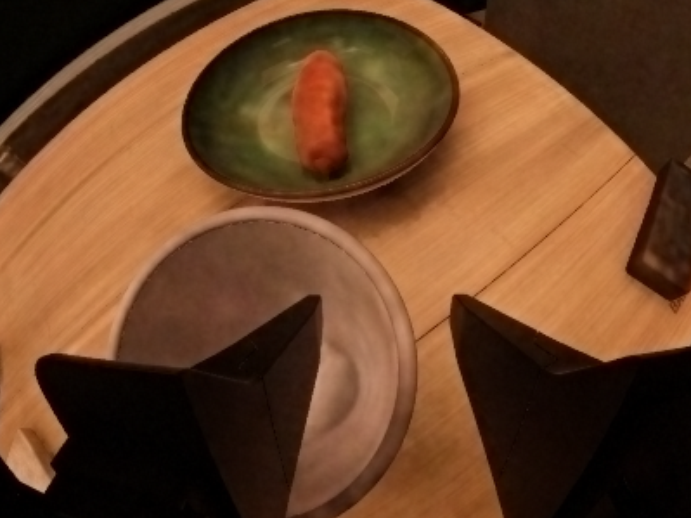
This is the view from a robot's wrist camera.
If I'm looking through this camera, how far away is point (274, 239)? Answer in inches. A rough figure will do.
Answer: 5in
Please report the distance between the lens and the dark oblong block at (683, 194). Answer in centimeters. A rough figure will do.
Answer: 20cm
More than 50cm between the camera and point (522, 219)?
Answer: no
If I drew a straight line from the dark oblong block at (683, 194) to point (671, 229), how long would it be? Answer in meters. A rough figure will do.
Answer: 0.04m
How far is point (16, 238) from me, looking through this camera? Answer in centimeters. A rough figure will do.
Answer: 30cm
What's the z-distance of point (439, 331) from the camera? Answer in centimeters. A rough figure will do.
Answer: 21cm
